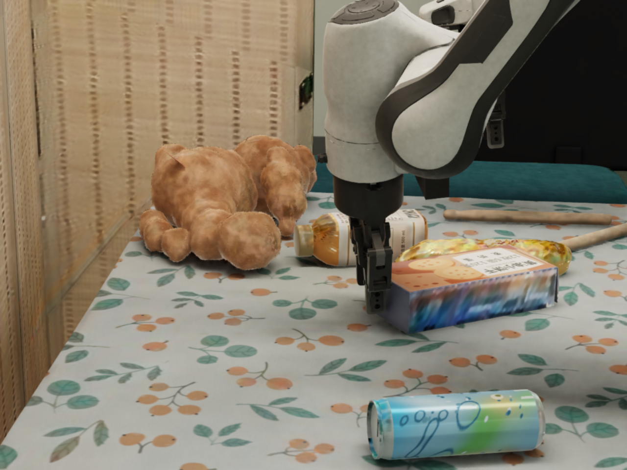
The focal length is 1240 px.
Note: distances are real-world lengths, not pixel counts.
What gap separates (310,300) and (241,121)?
0.76 metres

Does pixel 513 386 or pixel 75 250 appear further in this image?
pixel 75 250

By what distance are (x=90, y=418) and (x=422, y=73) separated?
442 mm

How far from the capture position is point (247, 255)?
149.9 cm

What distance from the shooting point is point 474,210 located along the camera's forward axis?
1.75 metres

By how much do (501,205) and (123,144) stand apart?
0.72 m

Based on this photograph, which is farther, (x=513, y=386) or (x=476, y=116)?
(x=513, y=386)

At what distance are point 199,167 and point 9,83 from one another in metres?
0.34

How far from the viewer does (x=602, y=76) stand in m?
2.78

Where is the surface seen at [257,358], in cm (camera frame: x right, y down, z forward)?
(-5.7, 12.8, 128.2)

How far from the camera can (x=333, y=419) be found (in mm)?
1152

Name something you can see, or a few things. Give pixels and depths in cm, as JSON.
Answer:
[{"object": "brown plush toy", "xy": [237, 216], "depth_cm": 150.6}, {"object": "blue can", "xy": [459, 434], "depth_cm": 106.0}, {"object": "wooden stick", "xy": [553, 217], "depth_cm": 174.4}]

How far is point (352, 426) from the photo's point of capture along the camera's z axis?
1.14m

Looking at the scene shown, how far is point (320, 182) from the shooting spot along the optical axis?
193.9 cm

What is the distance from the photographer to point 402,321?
1.36 meters

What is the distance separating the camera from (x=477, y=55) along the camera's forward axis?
110.0 centimetres

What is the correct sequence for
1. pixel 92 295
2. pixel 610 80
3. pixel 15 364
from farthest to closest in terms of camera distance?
1. pixel 610 80
2. pixel 92 295
3. pixel 15 364

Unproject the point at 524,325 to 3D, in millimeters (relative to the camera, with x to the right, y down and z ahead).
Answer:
(234, 101, 1382)
